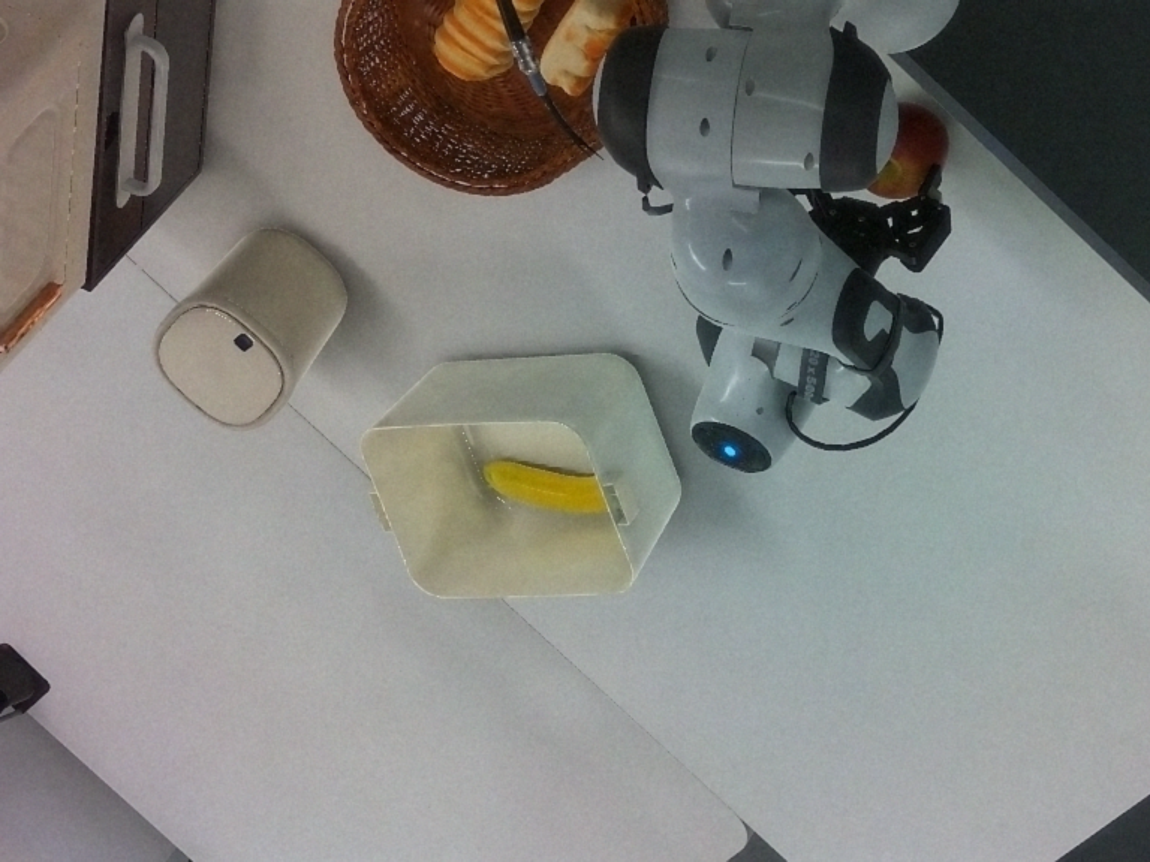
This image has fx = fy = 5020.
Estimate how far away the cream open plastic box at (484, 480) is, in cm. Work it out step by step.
Actual size ≈ 27.7 cm
Endpoints: (373, 487), (675, 469)
Apparent size = √((675 − 373)² + (487 − 469)²) = 303 px
Depth = focal length × actual size / apparent size = 5020 × 27.7 / 303 = 458.9 cm
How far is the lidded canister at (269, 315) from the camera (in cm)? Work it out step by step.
Actual size ≈ 18.3 cm
Endpoints: (185, 400), (326, 259)
Apparent size = √((326 − 185)² + (400 − 259)²) = 199 px
Depth = focal length × actual size / apparent size = 5020 × 18.3 / 199 = 461.6 cm
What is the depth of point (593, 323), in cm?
452.9
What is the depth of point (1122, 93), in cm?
510.2
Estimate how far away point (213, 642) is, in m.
4.976
